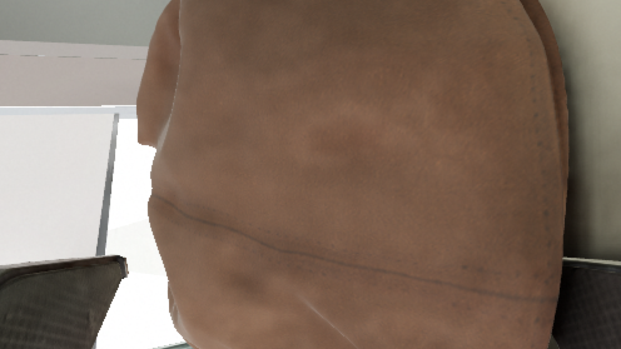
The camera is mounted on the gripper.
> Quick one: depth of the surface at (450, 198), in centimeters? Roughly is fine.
~7 cm
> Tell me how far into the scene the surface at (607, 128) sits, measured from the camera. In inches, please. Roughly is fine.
~3 in
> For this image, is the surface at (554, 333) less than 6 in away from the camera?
yes
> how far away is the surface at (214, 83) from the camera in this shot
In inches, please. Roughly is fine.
~4 in
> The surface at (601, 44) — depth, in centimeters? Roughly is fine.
~7 cm
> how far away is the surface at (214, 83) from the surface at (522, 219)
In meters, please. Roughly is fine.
~0.07 m
